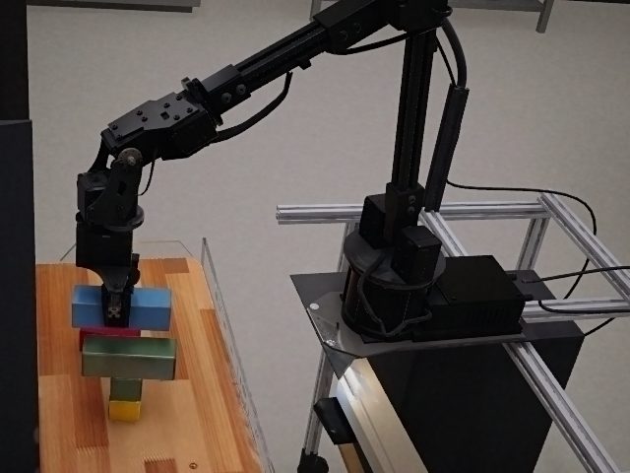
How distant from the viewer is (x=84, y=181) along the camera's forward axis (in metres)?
0.76

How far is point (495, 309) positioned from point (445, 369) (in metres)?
0.23

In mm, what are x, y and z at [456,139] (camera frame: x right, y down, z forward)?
(186, -128, 1208)

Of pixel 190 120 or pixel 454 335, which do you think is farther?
pixel 454 335

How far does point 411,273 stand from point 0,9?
0.49m

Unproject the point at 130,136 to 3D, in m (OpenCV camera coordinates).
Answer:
(-0.150, -0.081, 0.744)

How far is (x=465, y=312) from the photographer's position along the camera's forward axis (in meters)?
0.99

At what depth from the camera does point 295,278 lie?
1.07 m

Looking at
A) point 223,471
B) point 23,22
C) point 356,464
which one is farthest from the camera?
point 356,464

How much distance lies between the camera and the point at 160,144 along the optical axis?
0.76m

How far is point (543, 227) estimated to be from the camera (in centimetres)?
139.1

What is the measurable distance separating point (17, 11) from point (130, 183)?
0.928ft

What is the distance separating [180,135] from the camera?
737mm

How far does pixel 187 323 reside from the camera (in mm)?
1043

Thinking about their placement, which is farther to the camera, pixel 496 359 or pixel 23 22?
pixel 496 359

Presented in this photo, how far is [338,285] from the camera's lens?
106.8 cm

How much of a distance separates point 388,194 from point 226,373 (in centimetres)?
25.8
